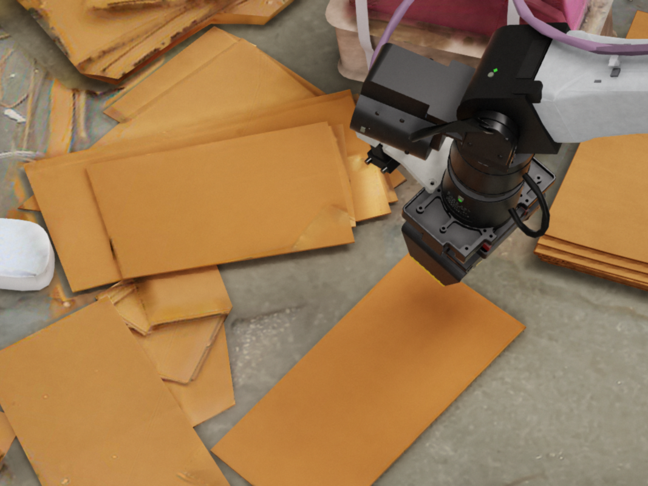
How far is the loose long sheet located at <65, 410> from where the picture was taken, in m? Number only.
Answer:
1.91
Could you tell me how far apart the foam offcut located at <10, 243> and the loose long sheet located at <65, 410> really are, in m? Number only.
Answer:
0.16
distance from camera to the brown sheet located at <338, 411>, in m? Number only.
Answer:
1.88
What's the distance to the surface at <480, 435> from the camera position, in m? Number only.
Answer:
1.86
